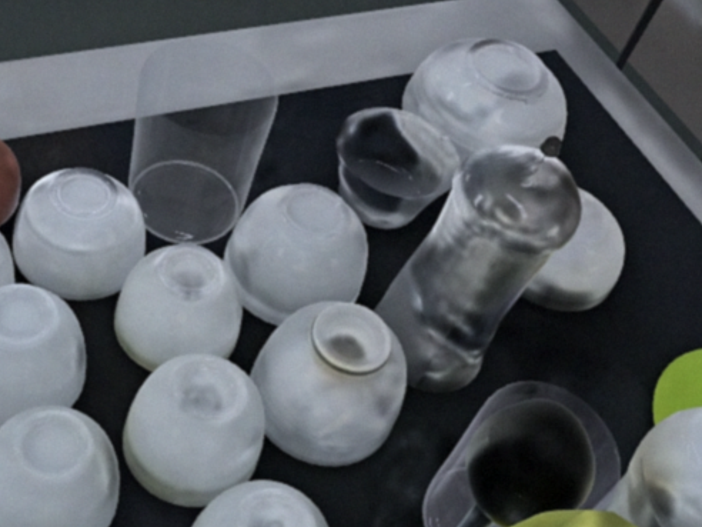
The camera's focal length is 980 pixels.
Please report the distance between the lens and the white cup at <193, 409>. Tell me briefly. The depth is 49.8 cm.
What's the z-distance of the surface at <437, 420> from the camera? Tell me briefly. The camera is 61.2 cm from the surface at <437, 420>.
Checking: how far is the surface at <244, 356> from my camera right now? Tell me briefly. Maybe 60.1 cm.
